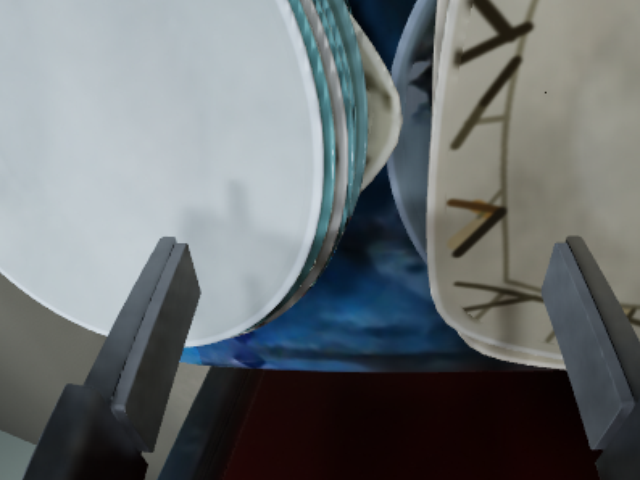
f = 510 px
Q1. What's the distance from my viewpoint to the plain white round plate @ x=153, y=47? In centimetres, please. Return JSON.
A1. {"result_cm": 15.1}

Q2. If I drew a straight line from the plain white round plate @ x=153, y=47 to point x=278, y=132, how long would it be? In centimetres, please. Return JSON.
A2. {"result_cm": 5.2}

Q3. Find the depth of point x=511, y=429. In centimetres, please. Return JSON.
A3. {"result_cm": 49.9}

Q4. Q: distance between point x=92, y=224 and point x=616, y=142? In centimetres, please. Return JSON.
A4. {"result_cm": 22.0}

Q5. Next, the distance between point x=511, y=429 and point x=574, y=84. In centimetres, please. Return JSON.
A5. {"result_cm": 44.6}

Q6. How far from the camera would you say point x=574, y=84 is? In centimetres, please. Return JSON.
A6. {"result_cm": 15.7}

